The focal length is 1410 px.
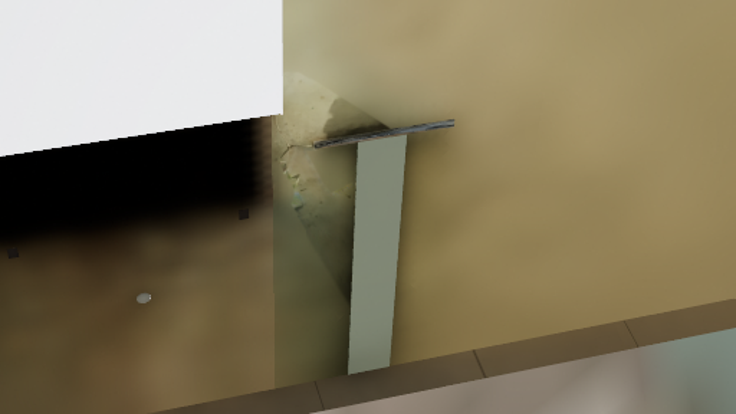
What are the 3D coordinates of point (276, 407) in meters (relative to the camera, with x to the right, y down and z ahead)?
(-0.304, 0.669, 4.711)

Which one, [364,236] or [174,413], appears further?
[174,413]

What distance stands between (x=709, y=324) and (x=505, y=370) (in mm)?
785

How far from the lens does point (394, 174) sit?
4226 mm

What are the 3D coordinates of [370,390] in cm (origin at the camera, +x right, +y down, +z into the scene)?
(0.7, 62.0, 477.9)

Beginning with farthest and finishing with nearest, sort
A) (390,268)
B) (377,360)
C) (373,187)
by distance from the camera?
(377,360) > (390,268) > (373,187)

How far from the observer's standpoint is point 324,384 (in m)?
4.79

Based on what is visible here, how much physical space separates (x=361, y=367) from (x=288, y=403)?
0.28 m

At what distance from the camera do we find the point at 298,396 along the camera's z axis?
4.75 meters

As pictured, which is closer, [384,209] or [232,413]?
[384,209]

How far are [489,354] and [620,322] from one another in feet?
1.66

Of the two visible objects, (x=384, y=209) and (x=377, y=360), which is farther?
(x=377, y=360)

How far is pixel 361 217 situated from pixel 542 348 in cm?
100.3

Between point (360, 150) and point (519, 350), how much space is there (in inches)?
46.77

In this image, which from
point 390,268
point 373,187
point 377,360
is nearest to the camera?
point 373,187

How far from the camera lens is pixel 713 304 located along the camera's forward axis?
512.5 cm

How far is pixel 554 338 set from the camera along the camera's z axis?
4.98 metres

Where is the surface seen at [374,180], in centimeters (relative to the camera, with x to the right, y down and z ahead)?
(1.9, -7.9, 421.9)

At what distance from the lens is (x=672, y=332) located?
5.02m

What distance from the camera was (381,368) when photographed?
484.8 centimetres

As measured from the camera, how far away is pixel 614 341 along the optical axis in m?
4.98

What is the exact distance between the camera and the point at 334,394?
4759mm

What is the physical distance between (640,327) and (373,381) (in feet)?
3.26
